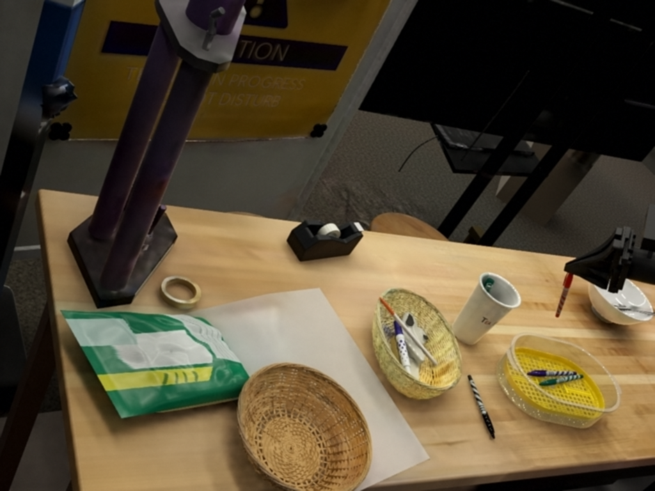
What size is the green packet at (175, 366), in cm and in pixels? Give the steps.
Real size ≈ 22.3 cm
Endpoints: (90, 364), (244, 368)
Size in the image = √((244 − 90)² + (368 − 364)²) = 154 px
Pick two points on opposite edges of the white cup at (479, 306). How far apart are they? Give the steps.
Real size ≈ 7.5 cm
Endpoints: (470, 295), (495, 324)
Size in the image = √((495 − 470)² + (324 − 295)²) = 38 px
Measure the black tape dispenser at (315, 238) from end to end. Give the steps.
Real size ≈ 15.5 cm
Endpoints: (287, 242), (361, 232)
Size in the image = √((361 − 287)² + (242 − 232)²) = 75 px
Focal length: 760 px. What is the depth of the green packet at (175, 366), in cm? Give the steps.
Depth = focal length × real size / size in the image = 760 × 22.3 / 154 = 110.1 cm
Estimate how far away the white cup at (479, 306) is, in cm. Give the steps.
Depth = focal length × real size / size in the image = 760 × 7.5 / 38 = 150.0 cm
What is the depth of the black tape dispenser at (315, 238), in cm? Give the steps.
Depth = focal length × real size / size in the image = 760 × 15.5 / 75 = 157.1 cm
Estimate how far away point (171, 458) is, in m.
1.02
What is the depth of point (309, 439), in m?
1.14
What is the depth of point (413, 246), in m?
1.69
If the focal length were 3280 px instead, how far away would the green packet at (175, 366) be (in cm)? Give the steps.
Depth = focal length × real size / size in the image = 3280 × 22.3 / 154 = 475.0 cm
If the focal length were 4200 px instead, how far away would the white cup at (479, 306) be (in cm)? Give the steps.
Depth = focal length × real size / size in the image = 4200 × 7.5 / 38 = 828.9 cm
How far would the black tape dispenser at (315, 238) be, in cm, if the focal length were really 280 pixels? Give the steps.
Depth = focal length × real size / size in the image = 280 × 15.5 / 75 = 57.9 cm
